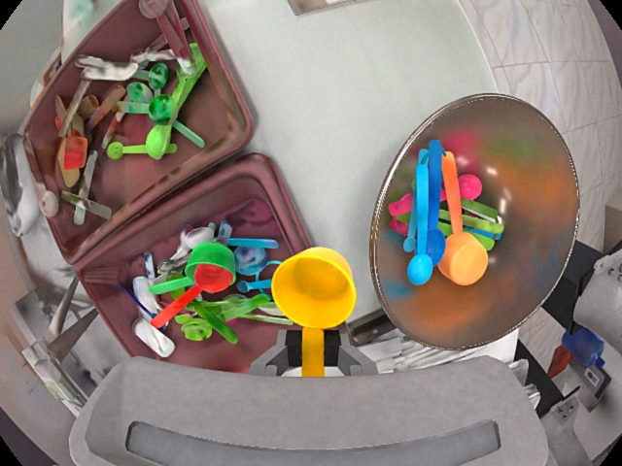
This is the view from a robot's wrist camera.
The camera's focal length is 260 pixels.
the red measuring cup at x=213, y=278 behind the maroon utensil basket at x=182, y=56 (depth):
10.3 cm
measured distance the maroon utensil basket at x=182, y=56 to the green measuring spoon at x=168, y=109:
6.0 cm
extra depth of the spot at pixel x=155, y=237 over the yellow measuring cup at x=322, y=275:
12.7 cm
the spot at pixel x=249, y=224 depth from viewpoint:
29.9 cm
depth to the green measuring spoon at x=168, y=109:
22.1 cm
